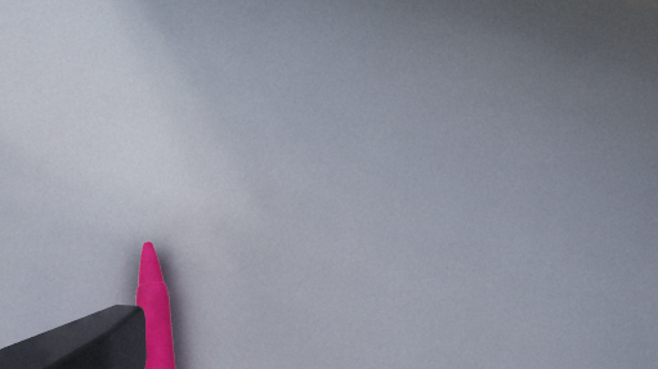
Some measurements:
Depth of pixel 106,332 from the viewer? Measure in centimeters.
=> 9 centimeters
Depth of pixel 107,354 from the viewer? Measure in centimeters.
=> 9 centimeters
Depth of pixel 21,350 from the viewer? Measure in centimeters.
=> 8 centimeters
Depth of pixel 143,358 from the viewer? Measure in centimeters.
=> 11 centimeters
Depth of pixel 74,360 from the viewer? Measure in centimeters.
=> 8 centimeters
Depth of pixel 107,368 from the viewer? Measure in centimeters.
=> 9 centimeters
